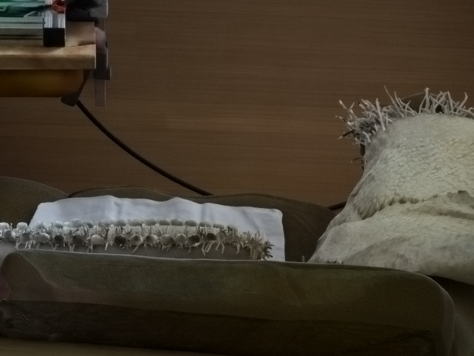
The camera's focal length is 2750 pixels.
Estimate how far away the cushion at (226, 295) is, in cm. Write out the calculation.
Physical span ~ 14.6 cm
Endpoints: (222, 354), (230, 259)
Span in pixels = sqrt((230 - 222)**2 + (354 - 259)**2) = 95 px
Distance = focal length * physical span / span in pixels = 2750 * 14.6 / 95 = 422.6 cm
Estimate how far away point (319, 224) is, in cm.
498.6
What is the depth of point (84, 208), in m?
4.98
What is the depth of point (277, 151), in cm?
605.9
